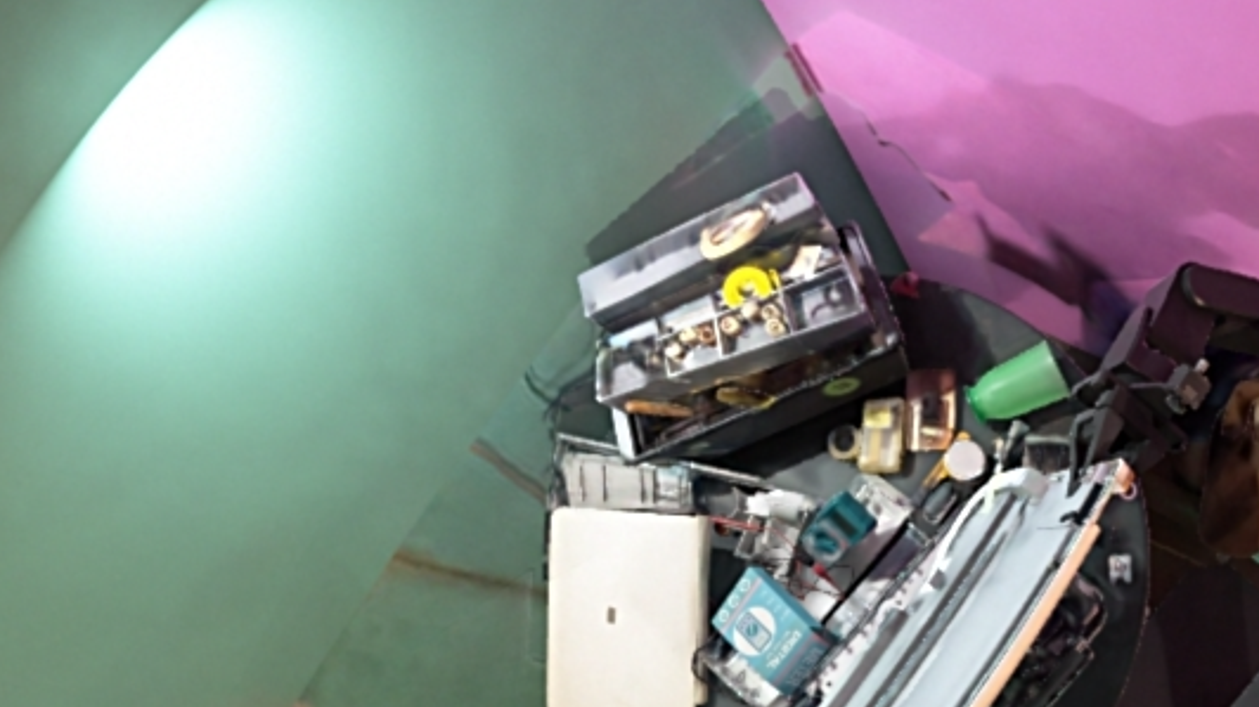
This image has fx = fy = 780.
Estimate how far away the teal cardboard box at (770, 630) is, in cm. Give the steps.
Real size ≈ 10.6 cm
Edges: (744, 657), (798, 603)
Apparent size = √((798 - 744)² + (657 - 603)²) = 76 px
Depth = focal length × real size / apparent size = 780 × 10.6 / 76 = 108.8 cm
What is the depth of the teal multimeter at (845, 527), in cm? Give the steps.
Real size ≈ 12.2 cm
Edges: (812, 572), (866, 501)
Apparent size = √((866 - 812)² + (572 - 501)²) = 89 px
Depth = focal length × real size / apparent size = 780 × 12.2 / 89 = 106.9 cm
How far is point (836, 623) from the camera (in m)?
1.03
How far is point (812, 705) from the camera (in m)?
0.93
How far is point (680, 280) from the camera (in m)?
1.10
